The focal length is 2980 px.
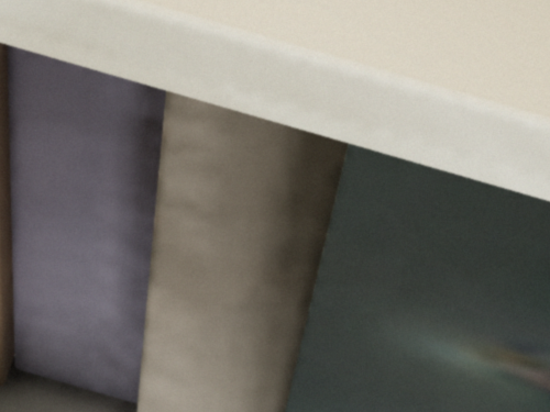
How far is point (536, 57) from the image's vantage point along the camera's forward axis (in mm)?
277

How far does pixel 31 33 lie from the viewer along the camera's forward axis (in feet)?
0.94

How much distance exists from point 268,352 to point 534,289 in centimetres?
11.3

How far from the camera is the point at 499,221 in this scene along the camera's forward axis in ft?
1.39

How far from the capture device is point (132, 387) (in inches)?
24.61

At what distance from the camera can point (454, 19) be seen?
0.911 feet

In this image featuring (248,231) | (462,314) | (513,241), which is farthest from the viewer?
(248,231)

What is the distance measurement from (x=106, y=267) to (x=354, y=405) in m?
0.08

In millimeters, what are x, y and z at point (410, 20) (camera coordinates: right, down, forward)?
(13, -17, 277)

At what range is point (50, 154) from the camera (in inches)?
20.64

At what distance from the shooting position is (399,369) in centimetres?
48.7

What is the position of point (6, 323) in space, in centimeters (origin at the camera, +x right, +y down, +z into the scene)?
(-5.5, 2.4, 60.5)

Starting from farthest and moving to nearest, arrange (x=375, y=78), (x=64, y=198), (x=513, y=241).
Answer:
(x=64, y=198), (x=513, y=241), (x=375, y=78)

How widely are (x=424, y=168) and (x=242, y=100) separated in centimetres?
12.9

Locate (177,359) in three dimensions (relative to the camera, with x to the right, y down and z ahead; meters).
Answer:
(-0.018, 0.029, 0.563)

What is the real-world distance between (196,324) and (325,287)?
84 millimetres

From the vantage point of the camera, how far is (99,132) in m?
0.51

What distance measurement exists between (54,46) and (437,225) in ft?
0.49

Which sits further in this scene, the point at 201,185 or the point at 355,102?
the point at 201,185

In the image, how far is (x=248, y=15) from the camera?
276 millimetres

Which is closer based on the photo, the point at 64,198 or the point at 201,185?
the point at 201,185

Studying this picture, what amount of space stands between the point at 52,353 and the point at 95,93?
0.13m

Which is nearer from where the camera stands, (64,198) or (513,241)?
(513,241)
